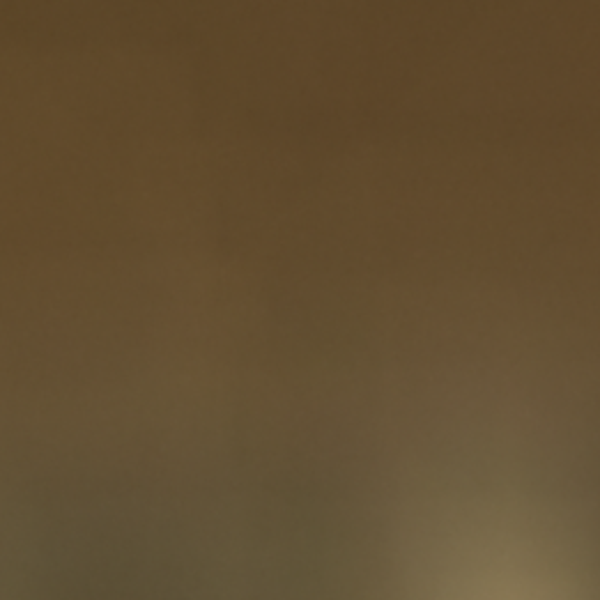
Estimate the camera's range to the point at <387, 5>. (Unit: inches) Roughly is fine.
Roughly 1 inch from the viewpoint.
More than 3 inches between the camera and the point at <591, 214>? Yes or no?
no
Tell me the distance between the camera and the point at <520, 79>. (Unit: inches) Roughly is fine.
1 inch or so.
Is the point at <385, 509> less than 2 inches from the camera? Yes or no?
yes
